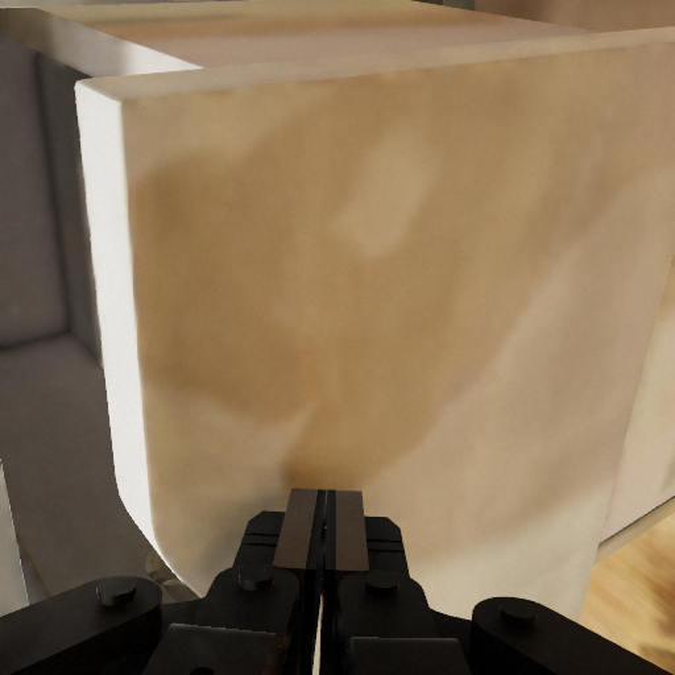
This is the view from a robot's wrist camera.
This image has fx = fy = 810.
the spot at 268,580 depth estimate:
11.1 cm
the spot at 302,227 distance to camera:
13.4 cm
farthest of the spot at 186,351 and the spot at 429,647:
the spot at 186,351
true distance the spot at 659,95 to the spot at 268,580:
14.2 cm
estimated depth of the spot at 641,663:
9.7 cm
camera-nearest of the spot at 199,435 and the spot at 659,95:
the spot at 199,435
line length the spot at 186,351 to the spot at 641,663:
7.9 cm
